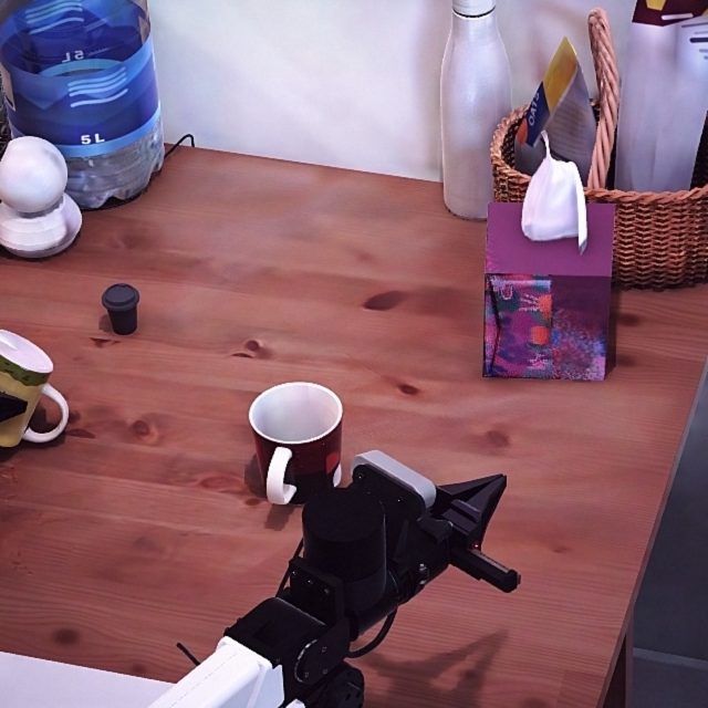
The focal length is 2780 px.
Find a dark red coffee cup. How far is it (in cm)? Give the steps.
Position in the image: (290, 470)
Edge pixels: (295, 382), (295, 504)
Size in the image = 504 - 382 = 122 px
Physical size: about 10.7 cm
Distance from the camera = focal length * physical size / size in the image = 2780 * 10.7 / 122 = 243.8 cm
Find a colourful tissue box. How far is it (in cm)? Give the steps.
Position in the image: (531, 294)
Edge pixels: (543, 378), (553, 159)
Size in the image = sqrt((553 - 543)^2 + (378 - 159)^2) = 219 px
Physical size: about 20.9 cm
Distance from the camera = focal length * physical size / size in the image = 2780 * 20.9 / 219 = 265.3 cm
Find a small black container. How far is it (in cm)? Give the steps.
Position in the image: (122, 318)
Edge pixels: (110, 323), (136, 318)
Size in the image = sqrt((136 - 110)^2 + (323 - 318)^2) = 26 px
Physical size: about 2.5 cm
Distance from the camera = focal length * physical size / size in the image = 2780 * 2.5 / 26 = 267.3 cm
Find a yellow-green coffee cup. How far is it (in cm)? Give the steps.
Position in the image: (20, 354)
Edge pixels: (34, 345), (34, 442)
Size in the image = 442 - 345 = 97 px
Physical size: about 8.9 cm
Distance from the camera = focal length * physical size / size in the image = 2780 * 8.9 / 97 = 255.1 cm
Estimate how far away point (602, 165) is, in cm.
257.4
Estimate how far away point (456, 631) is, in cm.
232.1
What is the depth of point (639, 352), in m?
2.587
